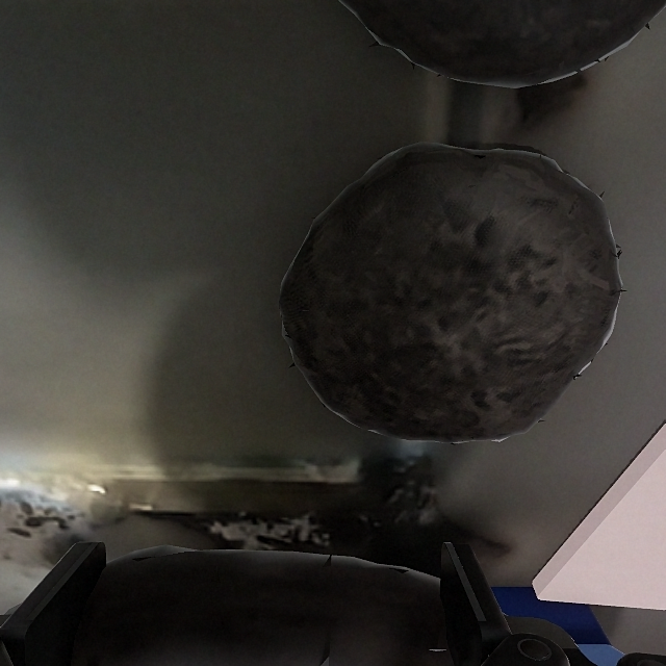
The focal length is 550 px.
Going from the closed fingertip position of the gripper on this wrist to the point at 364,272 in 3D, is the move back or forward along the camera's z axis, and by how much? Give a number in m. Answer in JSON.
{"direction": "forward", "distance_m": 0.150}

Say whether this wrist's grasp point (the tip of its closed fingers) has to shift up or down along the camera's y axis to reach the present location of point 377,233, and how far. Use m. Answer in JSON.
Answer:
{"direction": "up", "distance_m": 0.116}

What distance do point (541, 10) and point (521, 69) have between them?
0.025m

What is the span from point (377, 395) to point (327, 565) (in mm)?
214

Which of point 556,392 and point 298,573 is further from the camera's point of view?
point 556,392

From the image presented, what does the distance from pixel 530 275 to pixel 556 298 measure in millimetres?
25

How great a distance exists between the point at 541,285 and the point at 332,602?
0.237 metres

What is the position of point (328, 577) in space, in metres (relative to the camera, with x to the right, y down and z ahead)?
(-0.001, 0.062, 0.139)

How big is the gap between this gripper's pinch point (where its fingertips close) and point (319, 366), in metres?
0.191

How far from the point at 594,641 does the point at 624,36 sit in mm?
463

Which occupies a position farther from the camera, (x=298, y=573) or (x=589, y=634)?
(x=589, y=634)

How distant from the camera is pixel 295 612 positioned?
127 millimetres

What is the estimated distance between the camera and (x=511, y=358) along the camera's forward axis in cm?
34.0

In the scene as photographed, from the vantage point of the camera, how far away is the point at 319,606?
0.431 ft

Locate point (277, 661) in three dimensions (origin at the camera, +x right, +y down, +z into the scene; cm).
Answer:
(-1.2, 7.3, 12.3)

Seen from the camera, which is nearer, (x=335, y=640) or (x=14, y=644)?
(x=14, y=644)

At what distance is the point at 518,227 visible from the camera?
296 millimetres

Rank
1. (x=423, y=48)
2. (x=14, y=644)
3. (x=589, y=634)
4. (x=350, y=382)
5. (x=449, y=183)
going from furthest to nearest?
1. (x=589, y=634)
2. (x=350, y=382)
3. (x=449, y=183)
4. (x=423, y=48)
5. (x=14, y=644)

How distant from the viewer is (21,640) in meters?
0.104

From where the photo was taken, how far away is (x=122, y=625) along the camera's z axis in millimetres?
123

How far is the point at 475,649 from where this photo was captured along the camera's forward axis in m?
0.109

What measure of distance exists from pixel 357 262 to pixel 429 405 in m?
0.112

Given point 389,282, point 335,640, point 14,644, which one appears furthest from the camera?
point 389,282

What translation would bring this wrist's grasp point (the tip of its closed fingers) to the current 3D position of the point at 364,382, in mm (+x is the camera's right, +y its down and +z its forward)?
(35, -31, 190)

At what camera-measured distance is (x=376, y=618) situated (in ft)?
0.432

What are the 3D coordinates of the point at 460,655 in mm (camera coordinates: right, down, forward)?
(28, 71, 121)

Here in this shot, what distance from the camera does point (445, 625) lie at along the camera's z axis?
0.446 feet
